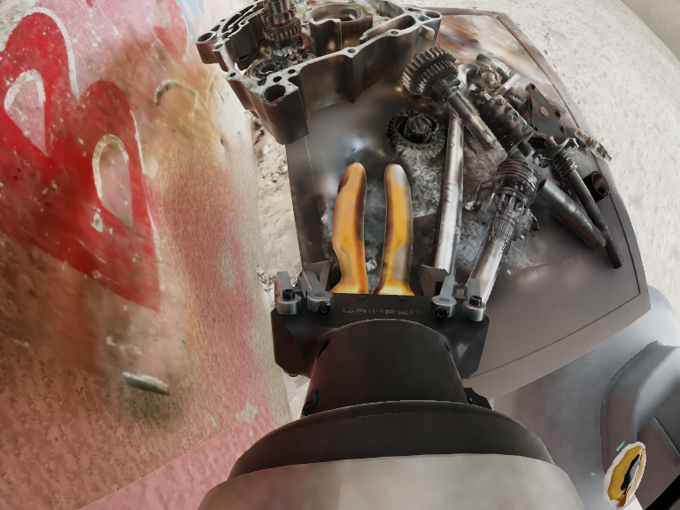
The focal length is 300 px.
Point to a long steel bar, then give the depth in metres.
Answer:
[447,229], 0.224 metres

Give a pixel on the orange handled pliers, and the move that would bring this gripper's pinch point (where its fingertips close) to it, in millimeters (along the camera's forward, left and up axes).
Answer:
(347, 204), offset (0, 21, 47)

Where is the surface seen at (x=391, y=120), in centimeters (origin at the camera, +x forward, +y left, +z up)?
(26.2, -4.9, 12.8)

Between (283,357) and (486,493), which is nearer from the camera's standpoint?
(486,493)

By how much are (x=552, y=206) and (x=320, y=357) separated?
260 millimetres

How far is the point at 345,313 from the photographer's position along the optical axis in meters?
0.121

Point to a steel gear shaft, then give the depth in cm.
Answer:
[434,83], 24.1 cm

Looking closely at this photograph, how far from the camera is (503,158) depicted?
0.230 metres

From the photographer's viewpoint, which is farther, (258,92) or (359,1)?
(359,1)

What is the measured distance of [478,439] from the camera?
0.104 feet

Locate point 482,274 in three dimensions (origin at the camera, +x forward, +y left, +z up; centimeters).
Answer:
(20.2, -10.5, -1.4)

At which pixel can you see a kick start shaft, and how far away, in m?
(514, 189), 0.211 m

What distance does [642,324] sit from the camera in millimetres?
372

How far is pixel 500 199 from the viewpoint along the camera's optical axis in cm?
20.6

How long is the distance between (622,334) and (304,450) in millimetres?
654

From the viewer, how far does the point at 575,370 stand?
0.376m

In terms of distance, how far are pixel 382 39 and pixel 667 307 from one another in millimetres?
791

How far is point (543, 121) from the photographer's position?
0.241m

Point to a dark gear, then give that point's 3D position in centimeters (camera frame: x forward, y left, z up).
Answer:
(428, 146), at (25.3, -8.1, 9.9)

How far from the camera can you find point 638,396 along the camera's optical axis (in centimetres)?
27.5

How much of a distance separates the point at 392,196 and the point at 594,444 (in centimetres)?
58.3
